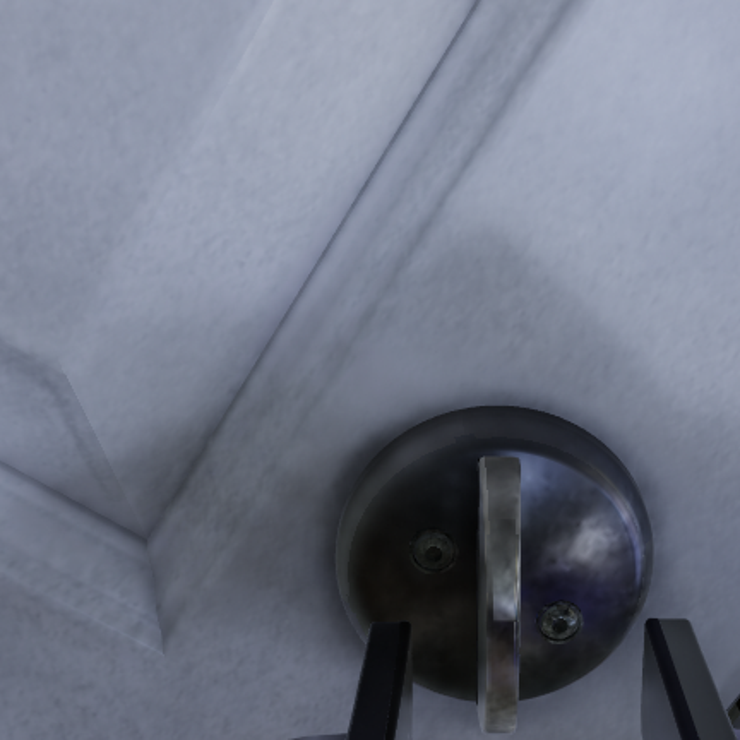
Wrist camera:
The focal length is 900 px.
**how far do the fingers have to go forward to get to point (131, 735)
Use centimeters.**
3 cm.

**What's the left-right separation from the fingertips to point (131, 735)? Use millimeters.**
Left 83 mm.

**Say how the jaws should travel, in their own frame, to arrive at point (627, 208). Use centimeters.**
Right 2 cm, then up 7 cm, then forward 3 cm.

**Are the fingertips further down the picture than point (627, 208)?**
Yes.

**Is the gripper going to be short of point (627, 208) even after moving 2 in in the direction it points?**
No.

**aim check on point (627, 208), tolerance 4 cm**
No.

